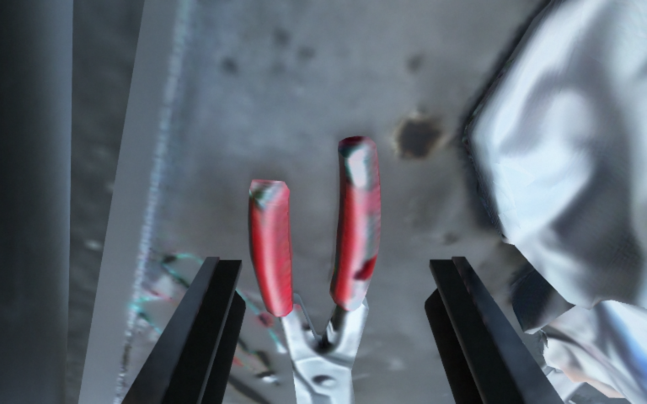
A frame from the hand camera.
Q1. Need to know the nearer one: the point at (506, 90) or the red handled tin snips at (270, 248).
A1. point at (506, 90)

Q2. When you look at this picture and think about how far things are from the camera, which would you say is nearer, the point at (41, 49) or the point at (616, 316)?
A2. point at (41, 49)

Q3. What's the camera depth reading for the point at (542, 152), in centimetres? Just the number.
A3. 11.7

Q4. I need to know: is the point at (480, 381) nearer the camera than the point at (585, 205) is? Answer yes or no.
A4. Yes.

Q5. Please tell me the depth of the point at (540, 124) as seen from the camera. I need it in centimetres. Just the number.
A5. 11.5

Q6. In the actual world, the red handled tin snips at (270, 248) is how far from the point at (480, 381), in centimetres? Just the number.
A6. 8.3

